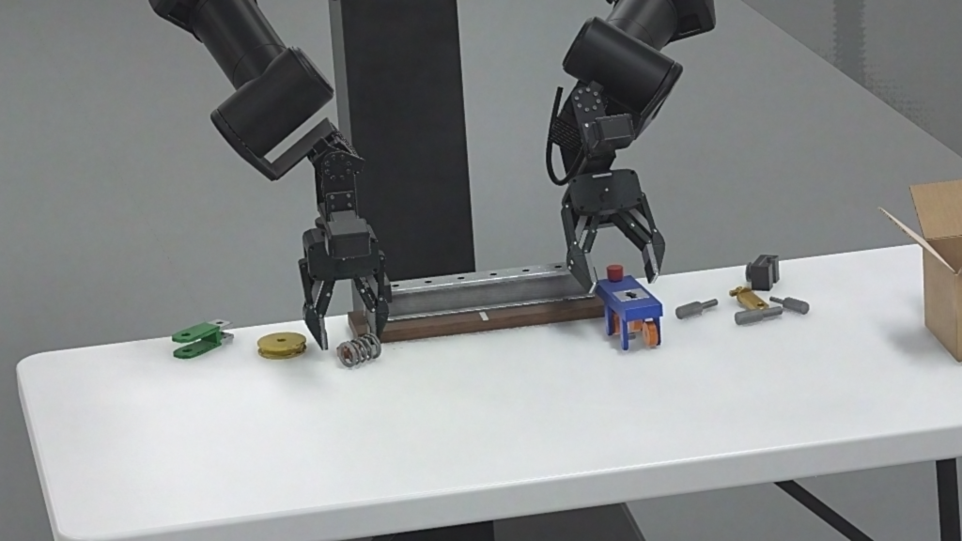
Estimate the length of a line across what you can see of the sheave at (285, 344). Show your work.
True size ~ 5.2 cm
Endpoints: (259, 347), (305, 343)
Apparent size = sqrt((305 - 259)**2 + (347 - 343)**2) = 46 px
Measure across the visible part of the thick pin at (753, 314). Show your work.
True size ~ 5.8 cm
Endpoints: (734, 319), (782, 309)
Apparent size = sqrt((782 - 734)**2 + (319 - 309)**2) = 49 px
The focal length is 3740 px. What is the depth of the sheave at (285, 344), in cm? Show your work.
Depth = focal length * true size / apparent size = 3740 * 5.2 / 46 = 422.8 cm
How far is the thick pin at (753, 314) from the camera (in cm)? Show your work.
Depth = focal length * true size / apparent size = 3740 * 5.8 / 49 = 442.7 cm
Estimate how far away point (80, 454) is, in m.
3.986
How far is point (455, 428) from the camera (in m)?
3.986
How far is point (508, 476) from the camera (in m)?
3.842
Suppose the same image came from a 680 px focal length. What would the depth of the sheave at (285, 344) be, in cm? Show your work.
Depth = focal length * true size / apparent size = 680 * 5.2 / 46 = 76.9 cm
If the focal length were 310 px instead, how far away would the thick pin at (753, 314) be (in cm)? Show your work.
Depth = focal length * true size / apparent size = 310 * 5.8 / 49 = 36.7 cm
